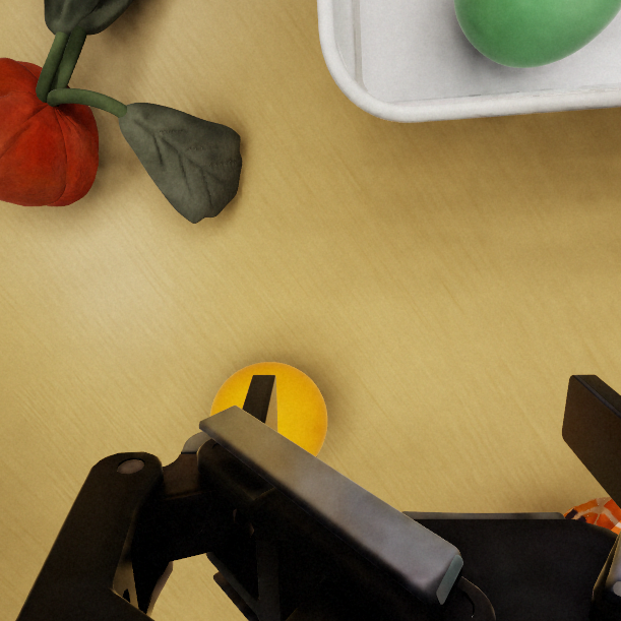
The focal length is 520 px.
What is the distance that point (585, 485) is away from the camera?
0.381m

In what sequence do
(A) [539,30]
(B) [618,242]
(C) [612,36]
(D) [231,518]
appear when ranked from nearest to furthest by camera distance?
1. (D) [231,518]
2. (A) [539,30]
3. (C) [612,36]
4. (B) [618,242]

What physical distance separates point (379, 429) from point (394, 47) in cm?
24.7

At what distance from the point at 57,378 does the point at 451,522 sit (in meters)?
0.353

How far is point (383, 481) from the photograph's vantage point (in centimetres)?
39.0

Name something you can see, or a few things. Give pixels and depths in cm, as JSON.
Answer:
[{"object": "red plush toy", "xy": [204, 168], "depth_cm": 30.0}]

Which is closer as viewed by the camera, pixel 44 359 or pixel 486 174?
pixel 486 174

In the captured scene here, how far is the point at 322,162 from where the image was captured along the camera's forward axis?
0.321 metres

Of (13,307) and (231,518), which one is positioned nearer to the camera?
(231,518)

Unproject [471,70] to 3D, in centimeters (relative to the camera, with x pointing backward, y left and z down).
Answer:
(-29.6, -9.1, -13.6)

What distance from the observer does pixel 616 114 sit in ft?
0.993

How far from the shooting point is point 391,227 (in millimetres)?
331

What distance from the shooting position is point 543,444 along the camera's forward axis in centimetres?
37.3

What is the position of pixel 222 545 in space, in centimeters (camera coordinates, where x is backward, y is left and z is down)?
(-11.2, 1.9, 5.0)

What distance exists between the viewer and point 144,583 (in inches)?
4.19

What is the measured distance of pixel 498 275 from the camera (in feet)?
1.104

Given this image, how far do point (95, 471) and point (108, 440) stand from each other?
314mm

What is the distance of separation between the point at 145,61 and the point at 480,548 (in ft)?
1.035
